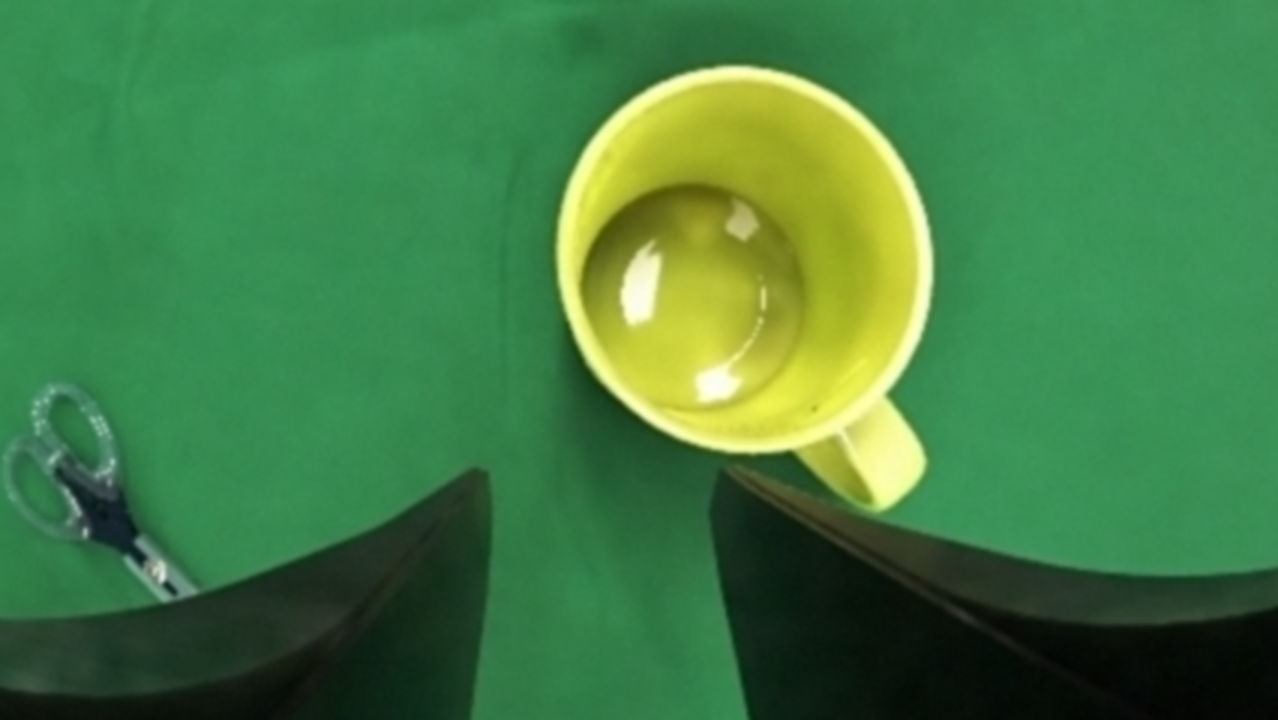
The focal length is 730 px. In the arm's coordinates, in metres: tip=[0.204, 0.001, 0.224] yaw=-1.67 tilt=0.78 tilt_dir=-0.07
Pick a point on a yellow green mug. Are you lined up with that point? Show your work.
Yellow green mug: at (763, 316)
Spot straight below the gripper: (590, 428)
Offset right in the picture ≈ 0.059 m
Offset up in the picture ≈ 0.037 m
Picture right, in the arm's axes = (cos(yaw), sin(yaw)) = (cos(-1.67), sin(-1.67)) = (-0.099, -0.995)
Picture up, in the arm's axes = (-sin(yaw), cos(yaw)) = (0.995, -0.099)
Move = offset right * picture right + offset up * picture up = 0.059 * (-0.099, -0.995) + 0.037 * (0.995, -0.099) = (0.031, -0.062) m
Goal = tip + move = (0.204, 0.001) + (0.031, -0.062) = (0.235, -0.061) m
Distance to move = sqrt(0.031^2 + (-0.062)^2) = 0.069 m
Lined up (within 0.02 m)? 0.069 >= 0.02, so no
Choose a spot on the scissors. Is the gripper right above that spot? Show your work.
Scissors: at (127, 535)
Spot straight below the gripper: (590, 428)
Offset right in the picture ≈ -0.176 m
Offset up in the picture ≈ -0.048 m
Picture right, in the arm's axes = (cos(yaw), sin(yaw)) = (cos(-1.67), sin(-1.67)) = (-0.099, -0.995)
Picture up, in the arm's axes = (-sin(yaw), cos(yaw)) = (0.995, -0.099)
Move = offset right * picture right + offset up * picture up = -0.176 * (-0.099, -0.995) + (-0.048) * (0.995, -0.099) = (-0.030, 0.180) m
Goal = tip + move = (0.204, 0.001) + (-0.030, 0.180) = (0.174, 0.181) m
Distance to move = sqrt((-0.030)^2 + 0.180^2) = 0.182 m
Lined up (within 0.02 m)? 0.182 >= 0.02, so no
